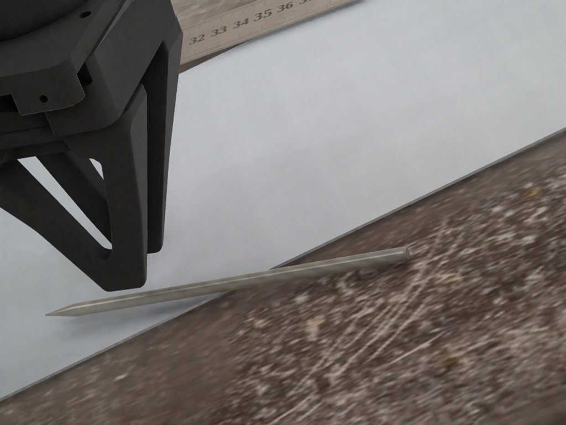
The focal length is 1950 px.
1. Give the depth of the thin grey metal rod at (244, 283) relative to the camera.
Somewhere near 627 mm.
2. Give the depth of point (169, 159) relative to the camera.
Somewhere near 736 mm.
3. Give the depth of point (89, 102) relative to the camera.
Somewhere near 557 mm.
